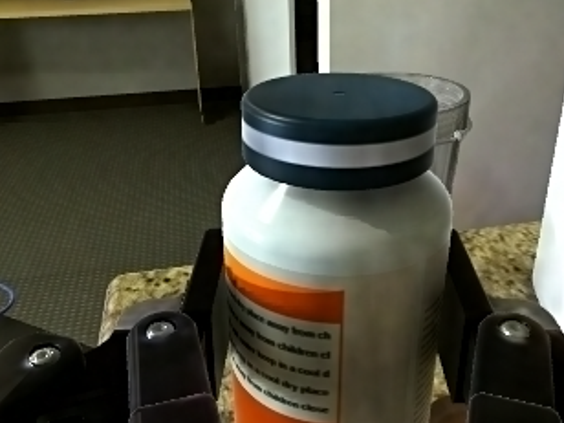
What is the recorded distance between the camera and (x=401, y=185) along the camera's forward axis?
0.363 ft

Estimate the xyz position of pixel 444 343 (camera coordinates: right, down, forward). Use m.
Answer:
(0.036, 0.028, 0.125)

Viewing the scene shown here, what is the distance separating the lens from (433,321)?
0.122 meters

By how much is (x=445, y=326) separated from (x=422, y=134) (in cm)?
4.4

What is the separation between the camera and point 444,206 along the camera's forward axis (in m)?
0.115

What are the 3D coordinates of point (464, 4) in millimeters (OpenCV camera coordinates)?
(531, -596, 1613)

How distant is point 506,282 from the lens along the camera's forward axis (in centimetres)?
45.1

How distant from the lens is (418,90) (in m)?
0.117

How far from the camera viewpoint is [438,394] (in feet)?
1.155

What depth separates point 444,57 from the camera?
1.676 m

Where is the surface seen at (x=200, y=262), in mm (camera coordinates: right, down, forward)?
(-17, 11, 126)

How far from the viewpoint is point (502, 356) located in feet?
0.303

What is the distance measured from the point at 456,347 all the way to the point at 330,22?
5.133 ft

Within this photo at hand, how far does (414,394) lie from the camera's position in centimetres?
12.6
